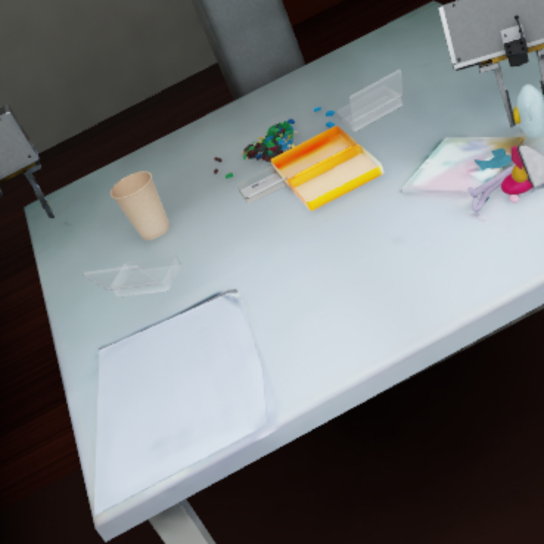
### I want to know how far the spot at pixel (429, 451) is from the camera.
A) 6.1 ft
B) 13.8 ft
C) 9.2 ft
A)

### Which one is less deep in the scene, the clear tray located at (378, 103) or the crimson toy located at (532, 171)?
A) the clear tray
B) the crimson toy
B)

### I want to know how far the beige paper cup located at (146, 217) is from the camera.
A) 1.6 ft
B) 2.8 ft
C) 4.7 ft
C)

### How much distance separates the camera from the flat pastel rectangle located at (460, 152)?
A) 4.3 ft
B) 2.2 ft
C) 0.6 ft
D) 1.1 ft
A)

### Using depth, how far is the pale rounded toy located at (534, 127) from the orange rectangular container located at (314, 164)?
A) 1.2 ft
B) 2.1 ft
A)

